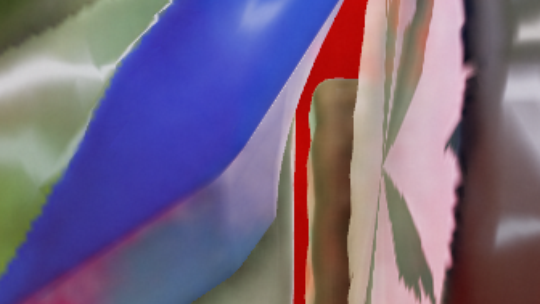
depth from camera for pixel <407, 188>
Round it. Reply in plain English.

About 8 cm.

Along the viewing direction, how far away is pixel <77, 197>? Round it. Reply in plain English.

Maybe 6 cm.

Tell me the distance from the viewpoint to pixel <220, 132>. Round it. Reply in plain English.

7 cm or so.

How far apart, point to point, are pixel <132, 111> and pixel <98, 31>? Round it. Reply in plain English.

About 1 cm.

